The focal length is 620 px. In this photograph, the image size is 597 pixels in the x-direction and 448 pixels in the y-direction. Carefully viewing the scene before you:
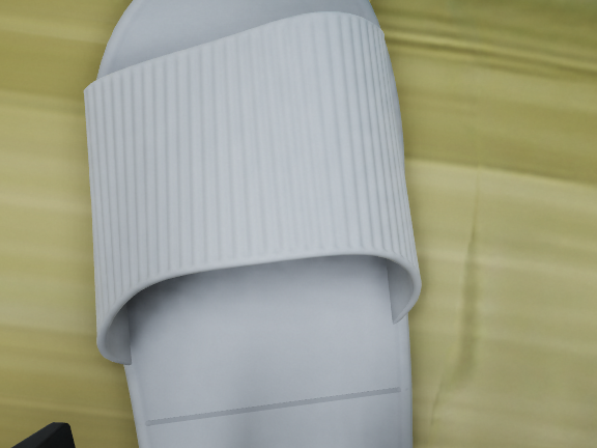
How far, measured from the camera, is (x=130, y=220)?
0.168 m

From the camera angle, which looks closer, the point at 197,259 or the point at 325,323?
the point at 197,259

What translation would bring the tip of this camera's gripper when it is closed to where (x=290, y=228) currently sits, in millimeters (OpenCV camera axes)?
(-12, -39, 43)

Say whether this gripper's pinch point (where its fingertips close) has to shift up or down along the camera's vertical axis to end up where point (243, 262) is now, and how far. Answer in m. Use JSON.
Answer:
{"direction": "up", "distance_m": 0.031}

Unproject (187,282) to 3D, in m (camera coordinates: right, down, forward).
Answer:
(-0.036, 0.019, 0.200)

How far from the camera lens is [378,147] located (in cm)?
16.7

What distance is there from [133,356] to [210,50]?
99 mm

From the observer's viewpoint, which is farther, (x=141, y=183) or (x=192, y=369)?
(x=192, y=369)

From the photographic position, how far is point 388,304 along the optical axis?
200 millimetres

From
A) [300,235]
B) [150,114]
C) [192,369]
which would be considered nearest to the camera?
[300,235]

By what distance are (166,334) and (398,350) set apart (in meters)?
0.075

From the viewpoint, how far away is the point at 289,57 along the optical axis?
0.534 feet

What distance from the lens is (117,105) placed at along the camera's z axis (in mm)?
178

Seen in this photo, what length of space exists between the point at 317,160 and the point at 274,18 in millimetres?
68

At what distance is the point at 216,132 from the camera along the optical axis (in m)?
0.161

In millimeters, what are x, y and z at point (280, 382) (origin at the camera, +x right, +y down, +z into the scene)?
(-6, 51, 200)

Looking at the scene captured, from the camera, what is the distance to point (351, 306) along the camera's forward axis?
20.0 centimetres

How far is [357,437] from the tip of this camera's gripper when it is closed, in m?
0.097

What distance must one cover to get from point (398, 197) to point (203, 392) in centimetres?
8.9

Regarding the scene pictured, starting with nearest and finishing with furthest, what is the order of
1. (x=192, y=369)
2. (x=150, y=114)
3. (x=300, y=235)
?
(x=300, y=235)
(x=150, y=114)
(x=192, y=369)

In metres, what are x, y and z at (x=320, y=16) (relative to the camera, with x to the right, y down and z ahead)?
(0.006, -0.056, 0.165)

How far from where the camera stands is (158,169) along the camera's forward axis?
0.166 metres

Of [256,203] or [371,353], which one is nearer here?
[256,203]

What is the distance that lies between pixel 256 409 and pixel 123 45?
0.409 feet

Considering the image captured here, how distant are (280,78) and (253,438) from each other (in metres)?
0.114

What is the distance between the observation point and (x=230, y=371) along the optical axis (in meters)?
0.199
